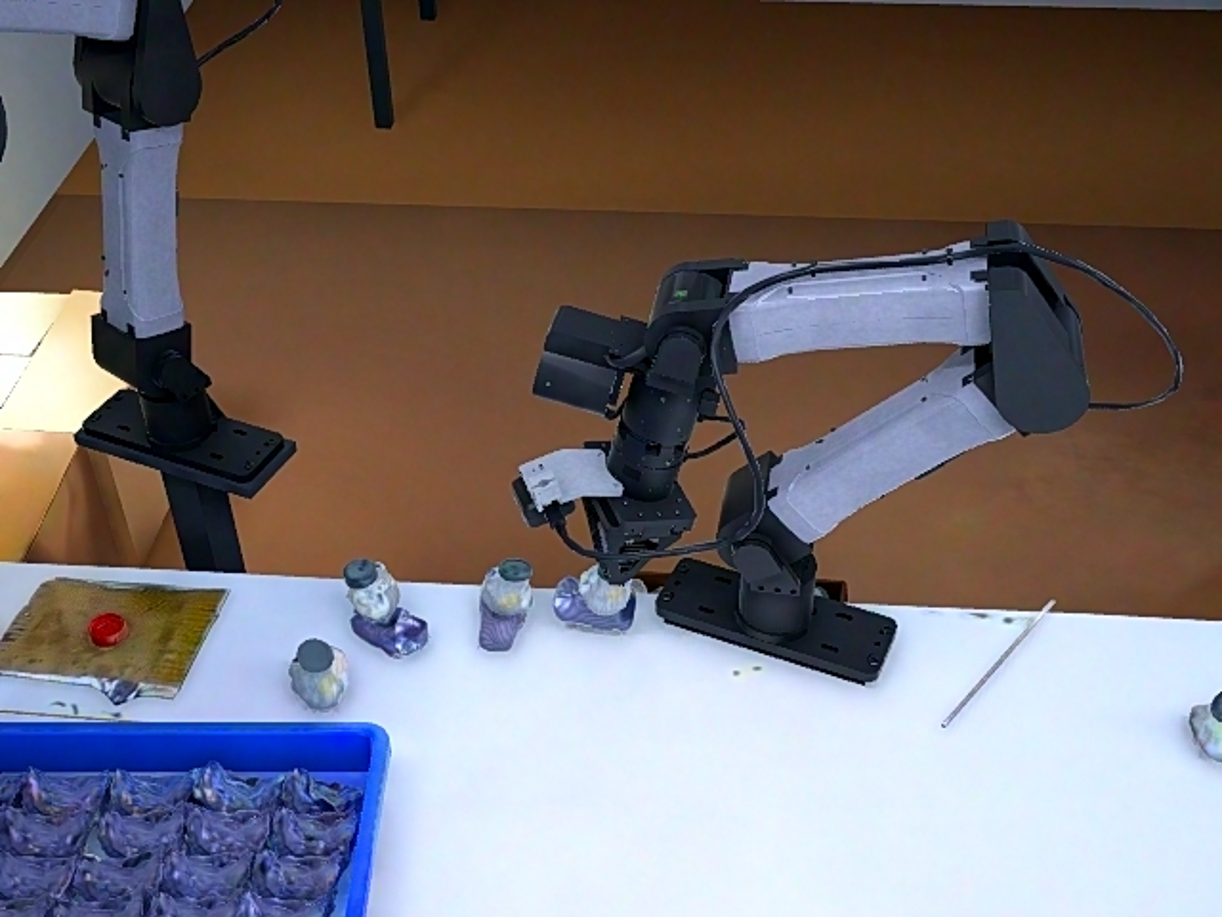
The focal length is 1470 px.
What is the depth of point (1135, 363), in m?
2.862
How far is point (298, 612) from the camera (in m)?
1.293
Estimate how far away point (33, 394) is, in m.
2.328
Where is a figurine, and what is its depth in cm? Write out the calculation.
Location: (596, 595)
Edges: (557, 586), (637, 601)
Size in pixels = √((637 - 557)² + (601 - 586)²) = 81 px
Real size ≈ 7.0 cm
Depth = focal length × real size / size in pixels = 1470 × 7.0 / 81 = 127.0 cm
